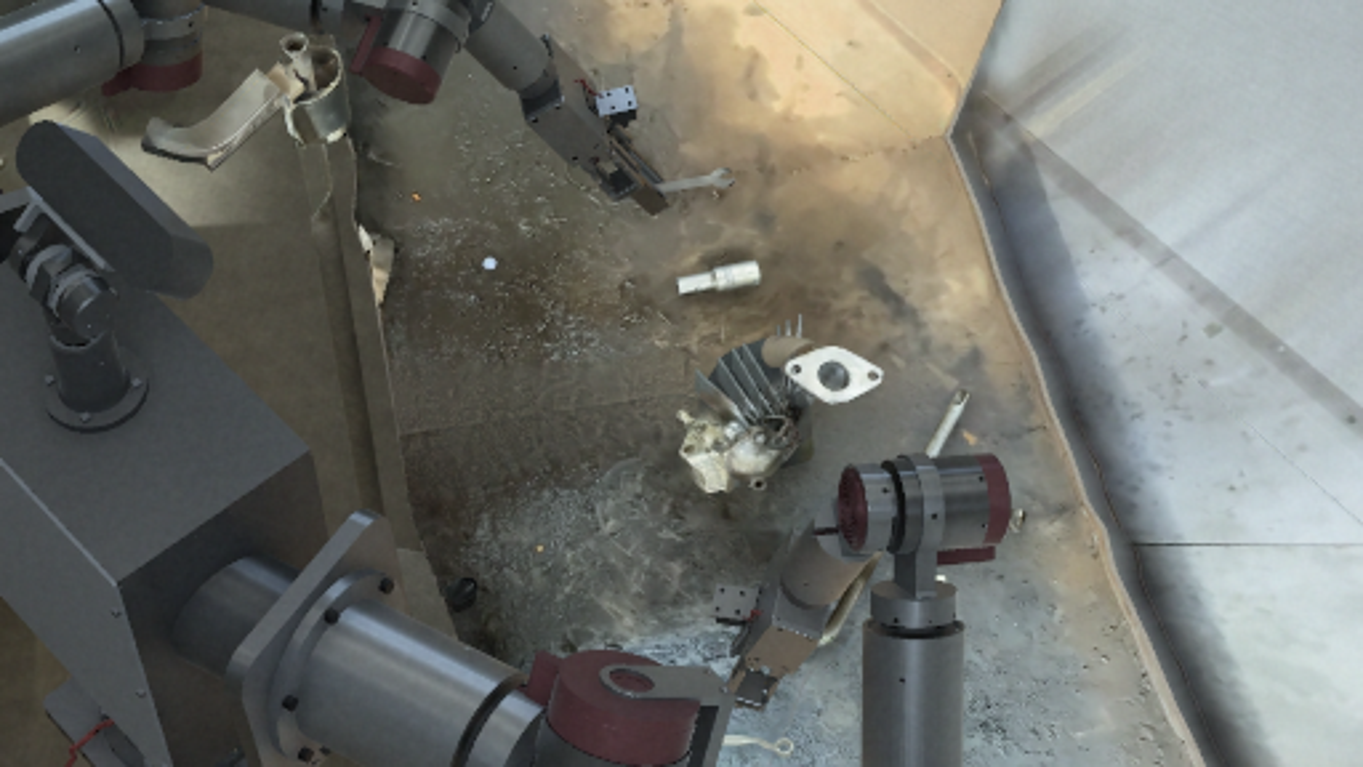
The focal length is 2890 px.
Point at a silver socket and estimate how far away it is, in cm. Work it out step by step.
Pixel: (746, 275)
Opposite edges: (676, 288), (758, 271)
Size in pixels = sqrt((758 - 676)**2 + (288 - 271)**2) = 84 px
Actual size ~ 7.6 cm
Depth = focal length * actual size / size in pixels = 2890 * 7.6 / 84 = 261.5 cm
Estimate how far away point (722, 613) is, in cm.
219.9
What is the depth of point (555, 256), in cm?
268.0
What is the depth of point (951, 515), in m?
1.994
